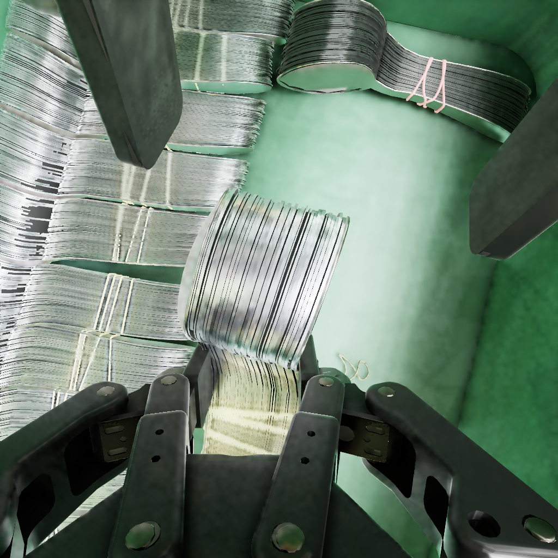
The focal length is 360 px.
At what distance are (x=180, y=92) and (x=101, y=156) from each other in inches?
7.86

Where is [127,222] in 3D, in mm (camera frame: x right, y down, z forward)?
(-105, -39, 250)

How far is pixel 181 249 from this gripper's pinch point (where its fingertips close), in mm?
118

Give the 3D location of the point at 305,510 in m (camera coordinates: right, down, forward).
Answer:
(0.005, 0.044, 0.069)

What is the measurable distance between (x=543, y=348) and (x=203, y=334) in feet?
0.63

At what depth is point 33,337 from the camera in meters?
0.25

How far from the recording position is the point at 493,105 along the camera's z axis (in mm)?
251

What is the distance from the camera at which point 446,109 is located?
0.832ft

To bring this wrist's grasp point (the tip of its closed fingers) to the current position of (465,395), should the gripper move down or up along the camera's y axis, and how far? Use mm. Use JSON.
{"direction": "down", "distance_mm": 51}

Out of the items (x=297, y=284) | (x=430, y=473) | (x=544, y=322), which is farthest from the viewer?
(x=544, y=322)

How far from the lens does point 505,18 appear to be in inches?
9.56

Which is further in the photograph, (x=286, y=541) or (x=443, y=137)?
(x=443, y=137)

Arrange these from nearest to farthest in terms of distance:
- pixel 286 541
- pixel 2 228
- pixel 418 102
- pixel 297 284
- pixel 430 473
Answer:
pixel 286 541, pixel 430 473, pixel 297 284, pixel 2 228, pixel 418 102

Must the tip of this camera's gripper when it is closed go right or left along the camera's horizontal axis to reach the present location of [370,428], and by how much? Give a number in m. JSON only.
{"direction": "right", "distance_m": 0.037}

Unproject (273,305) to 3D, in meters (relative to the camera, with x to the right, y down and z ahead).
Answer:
(-0.002, 0.009, 0.119)

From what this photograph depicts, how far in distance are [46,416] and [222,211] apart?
78mm

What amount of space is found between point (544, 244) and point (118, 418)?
0.810 feet

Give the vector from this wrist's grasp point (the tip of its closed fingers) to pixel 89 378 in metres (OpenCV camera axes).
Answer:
(-0.121, 0.035, 0.084)

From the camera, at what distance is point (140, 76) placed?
64 millimetres

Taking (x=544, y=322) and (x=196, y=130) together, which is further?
(x=196, y=130)

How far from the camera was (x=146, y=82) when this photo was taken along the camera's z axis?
6.6 centimetres

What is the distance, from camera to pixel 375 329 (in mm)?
265

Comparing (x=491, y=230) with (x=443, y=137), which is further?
(x=443, y=137)

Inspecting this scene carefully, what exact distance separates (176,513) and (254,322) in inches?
2.42

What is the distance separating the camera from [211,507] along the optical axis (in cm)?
7.7

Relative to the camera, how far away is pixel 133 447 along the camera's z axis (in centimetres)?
8.6

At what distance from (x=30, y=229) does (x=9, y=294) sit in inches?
1.79
